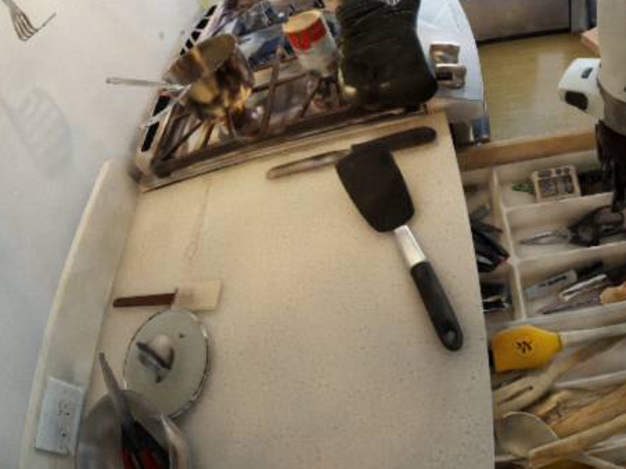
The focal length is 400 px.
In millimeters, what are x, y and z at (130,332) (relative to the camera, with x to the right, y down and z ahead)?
(-310, 167, 623)

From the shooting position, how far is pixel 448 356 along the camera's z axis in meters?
0.415

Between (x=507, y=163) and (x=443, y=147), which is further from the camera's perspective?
(x=507, y=163)

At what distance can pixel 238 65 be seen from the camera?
0.694 meters

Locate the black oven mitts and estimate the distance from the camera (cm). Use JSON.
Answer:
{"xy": [371, 60], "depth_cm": 59.3}

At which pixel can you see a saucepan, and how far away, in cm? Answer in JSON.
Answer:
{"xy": [211, 80], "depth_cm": 66.7}

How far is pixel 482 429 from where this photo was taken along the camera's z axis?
0.358 meters

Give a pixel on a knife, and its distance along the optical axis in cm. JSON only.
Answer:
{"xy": [412, 134], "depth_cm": 57.5}

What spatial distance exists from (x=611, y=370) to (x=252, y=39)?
1.131m

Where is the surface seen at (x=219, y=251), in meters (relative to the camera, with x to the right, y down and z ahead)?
(-0.150, 0.027, 0.634)

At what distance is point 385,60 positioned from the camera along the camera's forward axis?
0.580 meters

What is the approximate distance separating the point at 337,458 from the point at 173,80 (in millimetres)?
736

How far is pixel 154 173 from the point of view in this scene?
2.503ft

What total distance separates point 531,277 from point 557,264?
0.154ft

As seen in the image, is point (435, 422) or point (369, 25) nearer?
point (435, 422)

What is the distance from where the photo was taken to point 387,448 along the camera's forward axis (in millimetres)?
387

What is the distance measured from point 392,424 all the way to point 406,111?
1.493 ft

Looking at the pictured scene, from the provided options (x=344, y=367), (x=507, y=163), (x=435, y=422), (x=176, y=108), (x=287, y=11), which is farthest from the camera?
(x=287, y=11)

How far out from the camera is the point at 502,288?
22.31 inches

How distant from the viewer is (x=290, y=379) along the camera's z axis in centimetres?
47.5
